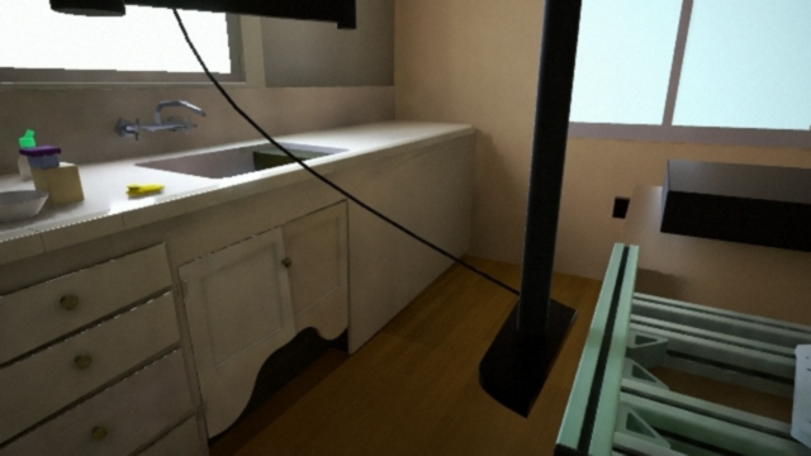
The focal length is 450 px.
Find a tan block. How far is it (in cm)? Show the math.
Position in the image: (51, 179)
Endpoints: (54, 167), (61, 204)
Size in pixels = sqrt((61 - 54)**2 + (204 - 167)**2) = 38 px
Physical size ~ 8.5 cm
Depth = focal length * physical size / size in pixels = 450 * 8.5 / 38 = 100.7 cm
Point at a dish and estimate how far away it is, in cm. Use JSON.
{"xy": [14, 209], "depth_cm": 88.8}
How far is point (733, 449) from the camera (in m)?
0.343
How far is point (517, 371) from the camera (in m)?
0.454
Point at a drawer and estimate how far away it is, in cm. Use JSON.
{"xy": [89, 367], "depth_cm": 97.4}
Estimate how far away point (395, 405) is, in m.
1.723
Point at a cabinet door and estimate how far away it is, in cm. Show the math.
Position in the image: (311, 257)
Endpoints: (313, 211), (313, 328)
Size in pixels = 328 - 211 = 117 px
Physical size ~ 45.7 cm
Depth = focal length * physical size / size in pixels = 450 * 45.7 / 117 = 175.8 cm
